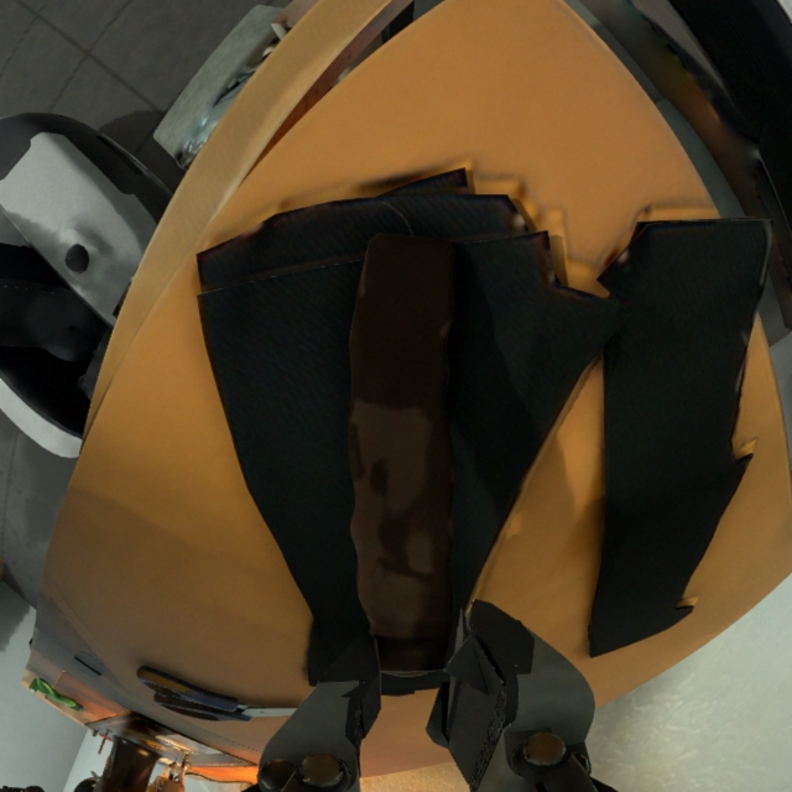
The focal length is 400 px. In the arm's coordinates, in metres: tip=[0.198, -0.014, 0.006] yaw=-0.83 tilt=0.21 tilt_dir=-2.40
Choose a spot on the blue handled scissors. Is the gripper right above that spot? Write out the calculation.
Blue handled scissors: at (178, 691)
Going straight down, the gripper lands at: (405, 552)
Offset right in the picture ~ -0.164 m
Offset up in the picture ~ -0.175 m
Picture right, in the arm's axes = (cos(yaw), sin(yaw)) = (cos(-0.83), sin(-0.83)) = (0.675, -0.738)
Picture up, in the arm's axes = (-sin(yaw), cos(yaw)) = (0.738, 0.675)
Move = offset right * picture right + offset up * picture up = -0.164 * (0.675, -0.738) + (-0.175) * (0.738, 0.675) = (-0.240, 0.003) m
Target = tip + move = (0.198, -0.014) + (-0.240, 0.003) = (-0.042, -0.011) m
Distance to move = sqrt((-0.240)**2 + 0.003**2) = 0.240 m
Lined up (within 0.02 m)? 0.240 >= 0.02, so no
